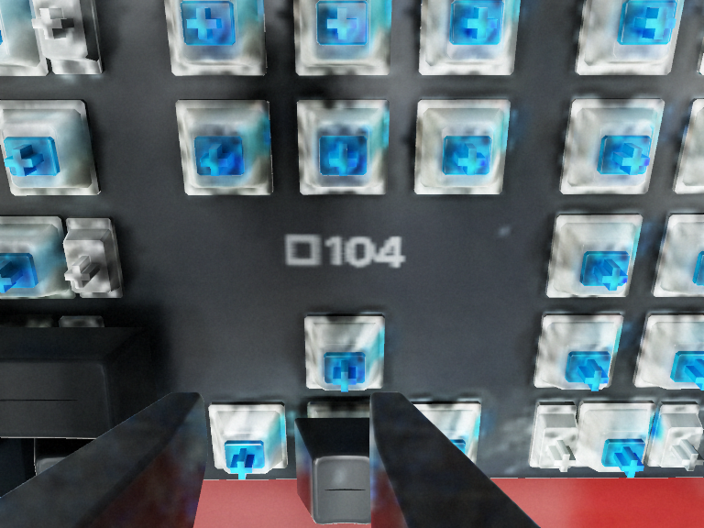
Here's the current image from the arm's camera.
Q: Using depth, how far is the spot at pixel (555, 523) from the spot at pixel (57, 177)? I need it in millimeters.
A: roughly 131 millimeters
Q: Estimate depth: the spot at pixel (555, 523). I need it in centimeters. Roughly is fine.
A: Around 15 centimeters.
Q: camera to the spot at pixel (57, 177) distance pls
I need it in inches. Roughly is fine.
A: Approximately 4 inches.
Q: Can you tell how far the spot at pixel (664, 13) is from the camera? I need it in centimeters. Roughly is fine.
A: 8 centimeters or so.
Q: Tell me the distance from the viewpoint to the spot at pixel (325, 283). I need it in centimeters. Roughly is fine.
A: It's roughly 11 centimeters from the lens.
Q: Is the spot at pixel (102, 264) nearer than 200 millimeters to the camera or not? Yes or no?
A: Yes.
